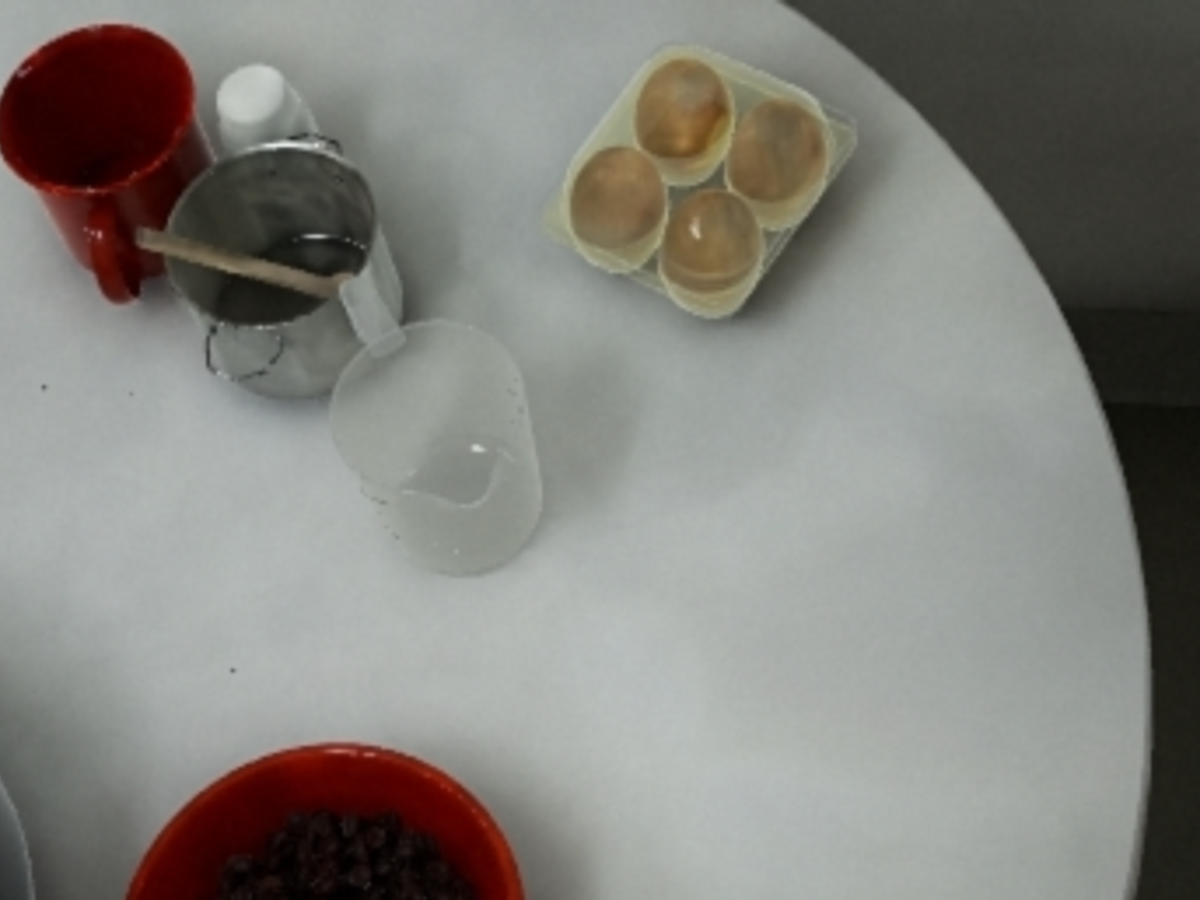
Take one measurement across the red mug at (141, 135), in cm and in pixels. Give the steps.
Real span: about 8.5 cm
Edge pixels: (42, 206), (195, 97)
Span in pixels = sqrt((195 - 42)^2 + (206 - 97)^2) = 188 px
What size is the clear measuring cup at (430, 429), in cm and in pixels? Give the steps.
Real span: about 10.7 cm
Edge pixels: (412, 322), (456, 573)
Span in pixels = sqrt((456 - 412)^2 + (573 - 322)^2) = 255 px
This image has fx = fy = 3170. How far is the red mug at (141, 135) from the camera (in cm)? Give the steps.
Distance = focal length * real span / span in pixels = 3170 * 8.5 / 188 = 143.3 cm
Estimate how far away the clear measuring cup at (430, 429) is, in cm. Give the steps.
Distance = focal length * real span / span in pixels = 3170 * 10.7 / 255 = 133.0 cm
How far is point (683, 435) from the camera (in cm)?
134.5
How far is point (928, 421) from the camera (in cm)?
132.2
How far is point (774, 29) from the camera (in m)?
1.425
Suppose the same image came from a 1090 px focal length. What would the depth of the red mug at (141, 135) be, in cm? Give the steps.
Distance = focal length * real span / span in pixels = 1090 * 8.5 / 188 = 49.3 cm
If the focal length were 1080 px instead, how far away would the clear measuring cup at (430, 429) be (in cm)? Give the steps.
Distance = focal length * real span / span in pixels = 1080 * 10.7 / 255 = 45.3 cm
